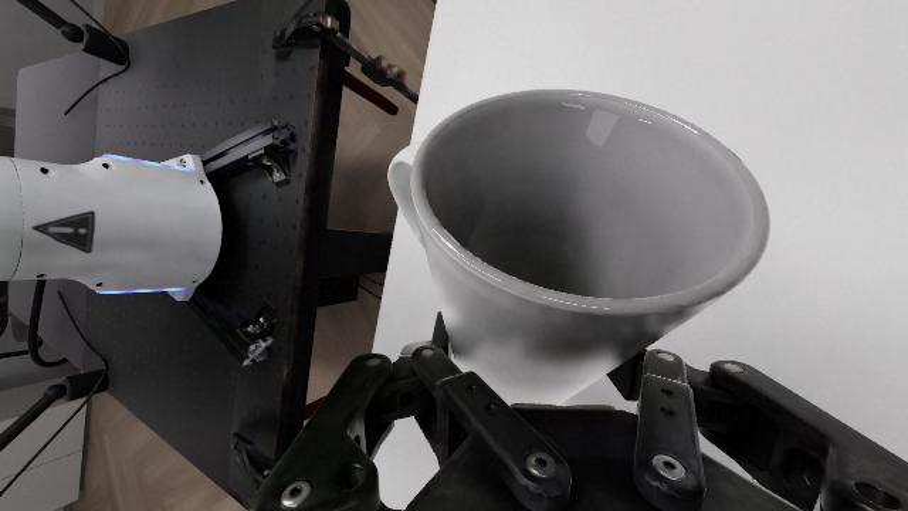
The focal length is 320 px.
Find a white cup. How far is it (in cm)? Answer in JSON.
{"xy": [633, 195], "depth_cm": 11.3}
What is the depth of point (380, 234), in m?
0.596
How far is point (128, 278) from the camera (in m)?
0.341
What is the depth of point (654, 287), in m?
0.104
